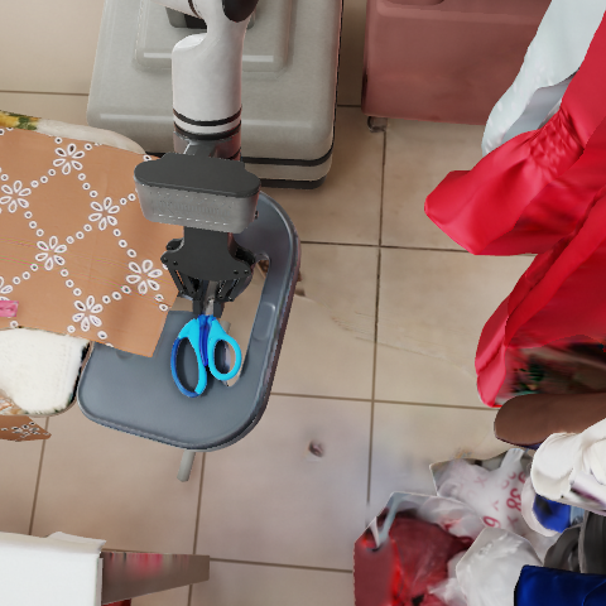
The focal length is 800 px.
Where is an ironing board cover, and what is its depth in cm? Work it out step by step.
Pixel: (49, 357)
Opposite edges: (6, 415), (26, 327)
Apparent span = √((26 - 6)² + (415 - 327)²) = 90 px
True span ≈ 9.2 cm
Distance = focal length · true span / apparent span = 800 · 9.2 / 90 = 81.8 cm
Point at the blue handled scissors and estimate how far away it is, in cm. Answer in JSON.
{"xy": [205, 337], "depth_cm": 81.3}
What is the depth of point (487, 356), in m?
1.038
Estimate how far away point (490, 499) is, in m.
1.505
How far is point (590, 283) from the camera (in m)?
0.723
